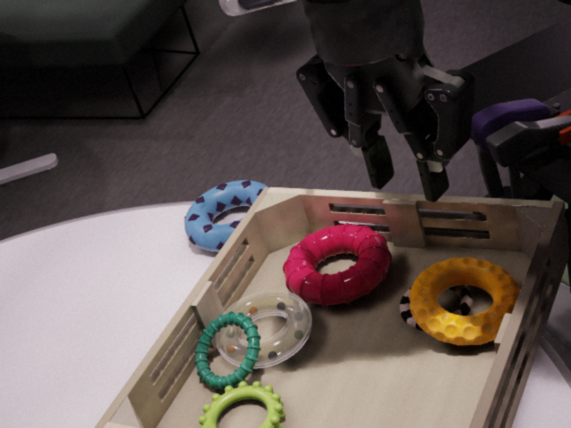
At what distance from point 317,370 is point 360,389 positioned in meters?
0.045

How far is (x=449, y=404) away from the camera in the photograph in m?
0.732

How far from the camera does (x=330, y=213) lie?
0.911 metres

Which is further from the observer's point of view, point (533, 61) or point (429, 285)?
point (533, 61)

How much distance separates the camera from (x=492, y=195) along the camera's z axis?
0.966 m

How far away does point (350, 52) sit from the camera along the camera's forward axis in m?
0.636

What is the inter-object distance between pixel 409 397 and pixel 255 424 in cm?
12.1

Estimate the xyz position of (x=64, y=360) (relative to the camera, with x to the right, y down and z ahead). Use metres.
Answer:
(-0.199, 0.132, 0.896)

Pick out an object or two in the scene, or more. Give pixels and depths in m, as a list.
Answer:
- clear ring [287,305]: 0.836 m
- yellow-orange ring [492,274]: 0.792 m
- teal green ring [203,372]: 0.811 m
- pinkish-red ring [369,269]: 0.841 m
- lime green ring [270,400]: 0.765 m

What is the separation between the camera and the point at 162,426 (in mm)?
791

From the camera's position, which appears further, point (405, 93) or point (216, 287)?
point (216, 287)

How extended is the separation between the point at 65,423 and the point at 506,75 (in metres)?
0.590

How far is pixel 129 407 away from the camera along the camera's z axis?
745 mm

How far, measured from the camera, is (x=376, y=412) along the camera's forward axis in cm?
74.4

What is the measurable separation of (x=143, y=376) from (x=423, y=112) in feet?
0.977

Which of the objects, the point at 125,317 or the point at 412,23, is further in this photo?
the point at 125,317

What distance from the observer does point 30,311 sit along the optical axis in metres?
0.970

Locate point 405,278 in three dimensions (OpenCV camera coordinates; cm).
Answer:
(10.3, 5.6, 85.6)
